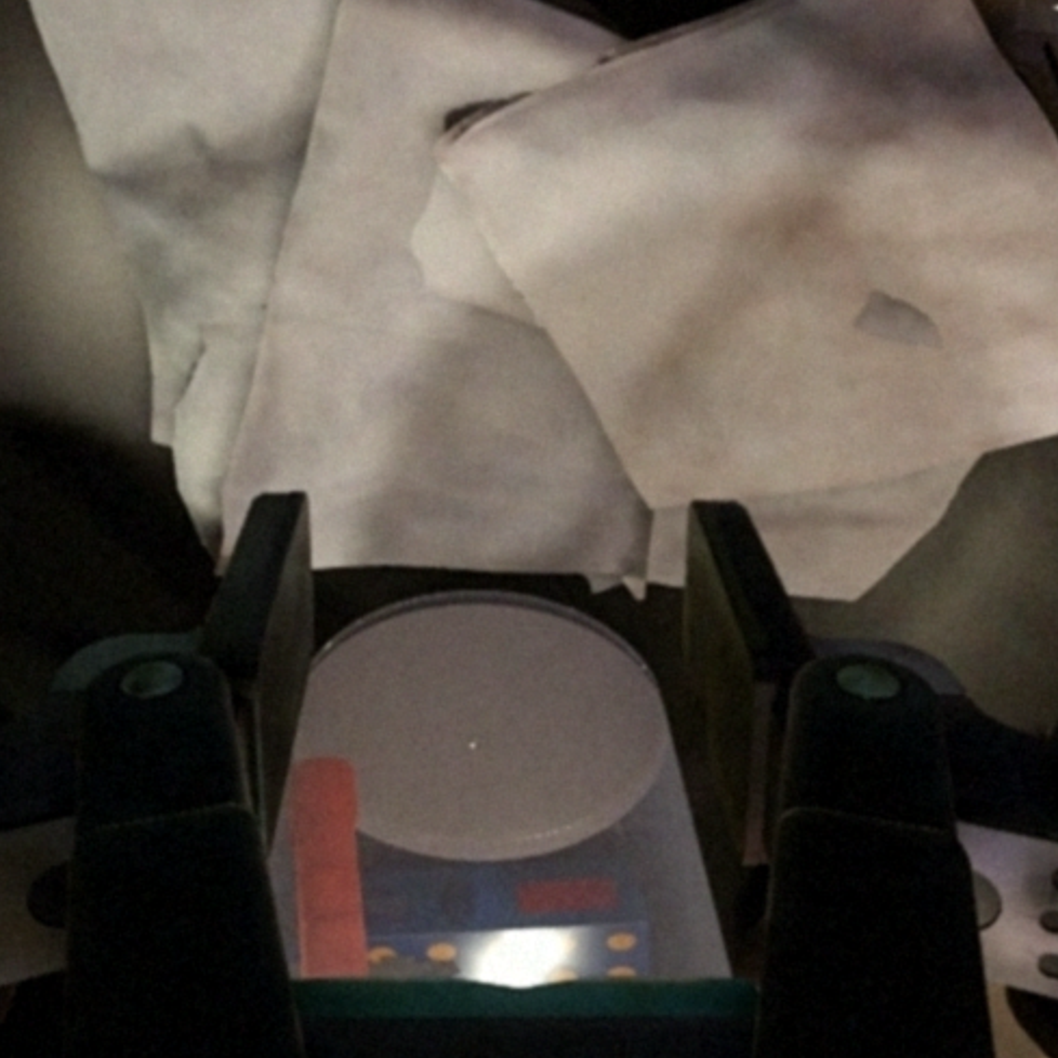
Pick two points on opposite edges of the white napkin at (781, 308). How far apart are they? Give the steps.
Physical span ≈ 15.7 cm
Endpoints: (669, 30), (852, 484)
Apparent span = √((852 − 669)² + (484 − 30)²) = 489 px
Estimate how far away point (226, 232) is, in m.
0.382
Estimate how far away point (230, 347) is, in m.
0.403
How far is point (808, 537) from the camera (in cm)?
44.4
